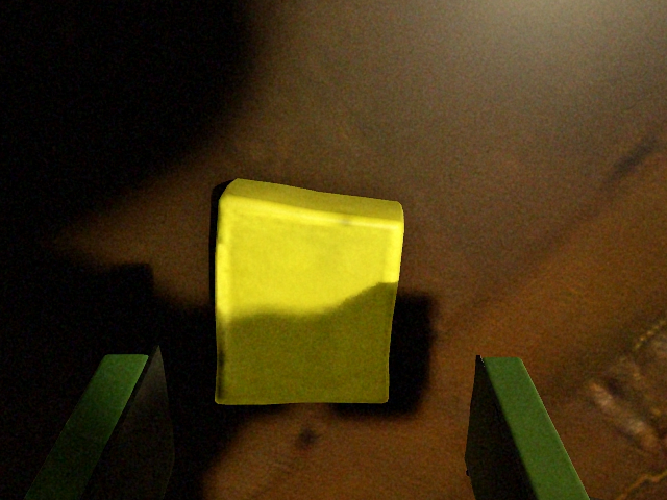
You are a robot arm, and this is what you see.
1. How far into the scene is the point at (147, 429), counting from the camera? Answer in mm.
That's 85 mm.
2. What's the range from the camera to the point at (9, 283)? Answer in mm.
Close to 148 mm.
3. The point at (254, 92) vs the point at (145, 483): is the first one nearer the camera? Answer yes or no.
no
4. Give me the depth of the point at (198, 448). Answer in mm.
Estimated at 167 mm.
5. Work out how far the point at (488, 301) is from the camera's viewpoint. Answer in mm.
145 mm.
